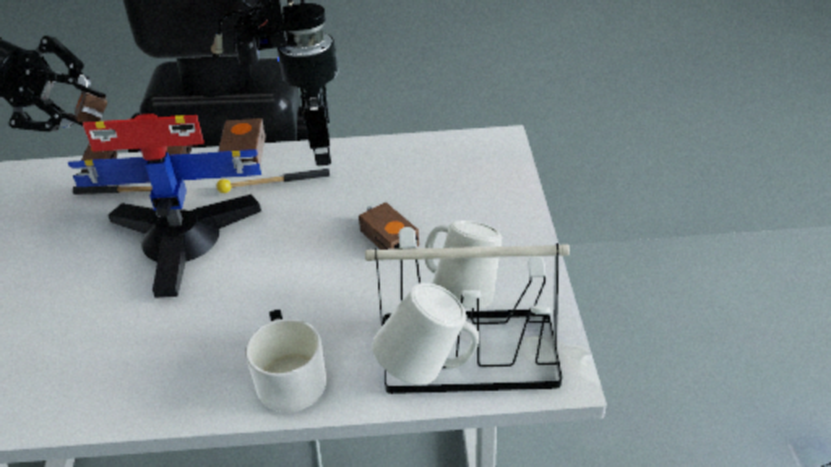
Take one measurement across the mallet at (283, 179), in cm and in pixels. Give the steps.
Physical span ≈ 18.0 cm
Endpoints: (216, 186), (329, 175)
Span in pixels = √((329 − 216)² + (186 − 175)²) = 114 px
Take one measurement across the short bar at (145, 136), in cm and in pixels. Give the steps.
Physical span ≈ 14.9 cm
Endpoints: (90, 144), (201, 130)
Span in pixels = √((201 − 90)² + (144 − 130)²) = 112 px
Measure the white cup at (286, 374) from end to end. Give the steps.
Physical span ≈ 12.6 cm
Endpoints: (277, 309), (292, 411)
Span in pixels = √((292 − 277)² + (411 − 309)²) = 103 px
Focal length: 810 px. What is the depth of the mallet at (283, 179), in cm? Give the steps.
Distance from the camera = focal length × physical span ÷ span in pixels = 810 × 18.0 ÷ 114 = 127.9 cm
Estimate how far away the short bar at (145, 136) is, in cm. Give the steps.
Distance from the camera = focal length × physical span ÷ span in pixels = 810 × 14.9 ÷ 112 = 107.8 cm
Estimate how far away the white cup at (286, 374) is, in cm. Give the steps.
Distance from the camera = focal length × physical span ÷ span in pixels = 810 × 12.6 ÷ 103 = 99.1 cm
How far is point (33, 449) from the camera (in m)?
0.949
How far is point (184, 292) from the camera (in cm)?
113.4
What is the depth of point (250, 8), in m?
1.019
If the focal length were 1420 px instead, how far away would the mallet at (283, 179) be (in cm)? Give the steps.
Distance from the camera = focal length × physical span ÷ span in pixels = 1420 × 18.0 ÷ 114 = 224.2 cm
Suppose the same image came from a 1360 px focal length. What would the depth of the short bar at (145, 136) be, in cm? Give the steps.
Distance from the camera = focal length × physical span ÷ span in pixels = 1360 × 14.9 ÷ 112 = 180.9 cm
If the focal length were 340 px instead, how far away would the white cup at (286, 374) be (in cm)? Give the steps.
Distance from the camera = focal length × physical span ÷ span in pixels = 340 × 12.6 ÷ 103 = 41.6 cm
